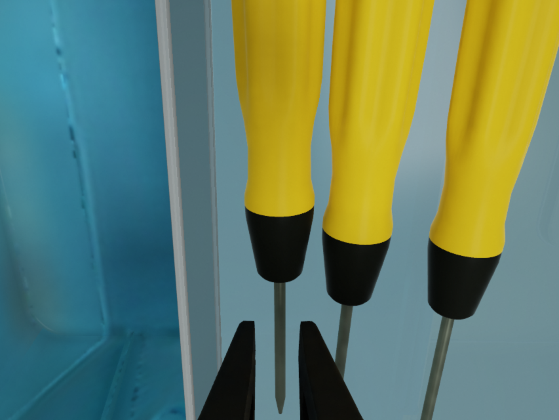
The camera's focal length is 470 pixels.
Q1. The spot at (80, 94) or the spot at (366, 201), farther from camera?
A1. the spot at (80, 94)

Q2. Depth reading at the spot at (467, 177)? Use centimeters.
A2. 9.8 centimetres

Q3. Is the spot at (112, 81) or is the spot at (449, 211) the farther one from the camera?
A3. the spot at (112, 81)

Q4. Tell me the distance from the viewpoint to the yellow handled screwdriver at (522, 31). Use centimeters.
A4. 8.5 centimetres

Q5. Quick one: the spot at (316, 43) nearer the lens than the spot at (87, 323)?
A5. yes

